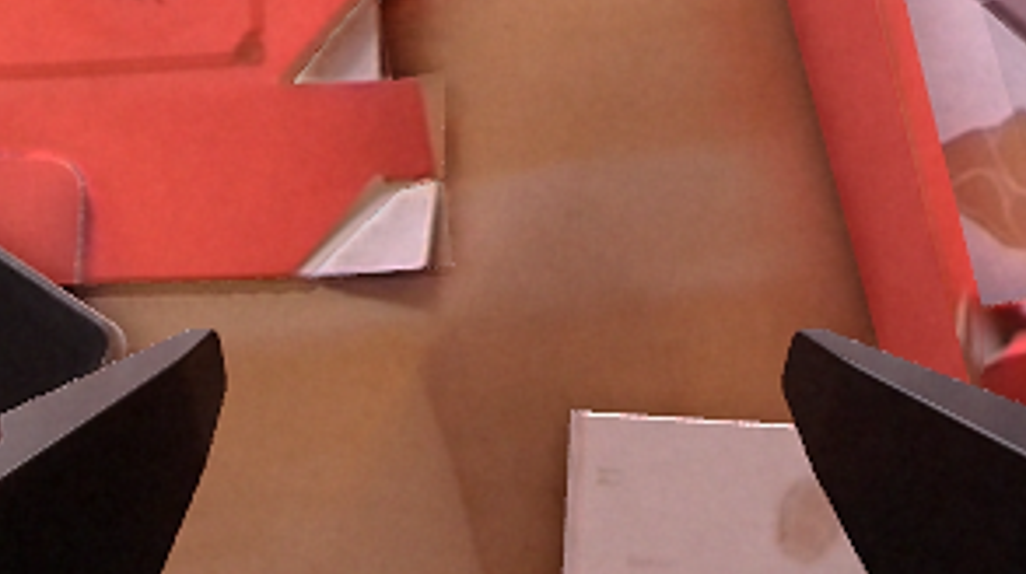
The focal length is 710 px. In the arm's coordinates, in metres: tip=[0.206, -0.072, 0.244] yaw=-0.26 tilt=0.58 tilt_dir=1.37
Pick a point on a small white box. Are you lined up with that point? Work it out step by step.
Small white box: pixel (744, 512)
Where the gripper would land: (490, 382)
Error right in the image ≈ 0.073 m
Error up in the image ≈ -0.038 m
Image right, in the arm's axes = (cos(yaw), sin(yaw)) = (cos(-0.26), sin(-0.26)) = (0.966, -0.257)
Image up, in the arm's axes = (-sin(yaw), cos(yaw)) = (0.257, 0.966)
Move = error right × image right + error up × image up = 0.073 × (0.966, -0.257) + (-0.038) × (0.257, 0.966) = (0.061, -0.055) m
Target = tip + move = (0.206, -0.072) + (0.061, -0.055) = (0.267, -0.127) m
Distance to move = √(0.061² + (-0.055)²) = 0.082 m
Lined up (within 0.02 m)? 0.082 ≥ 0.02, so no
